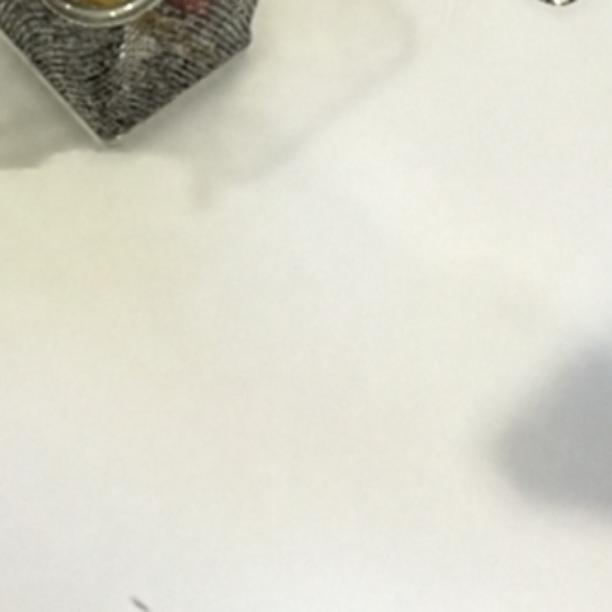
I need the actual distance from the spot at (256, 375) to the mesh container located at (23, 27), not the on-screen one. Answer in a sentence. The distance is about 5.4 inches.
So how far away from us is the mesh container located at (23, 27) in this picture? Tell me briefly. About 17.1 inches from the camera.
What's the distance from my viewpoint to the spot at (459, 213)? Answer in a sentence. It's 18.6 inches away.
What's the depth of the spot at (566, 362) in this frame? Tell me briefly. 18.0 inches, roughly.
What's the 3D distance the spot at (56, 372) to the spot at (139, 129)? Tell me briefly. ~3.6 inches
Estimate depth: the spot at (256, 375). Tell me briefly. 17.5 inches or so.
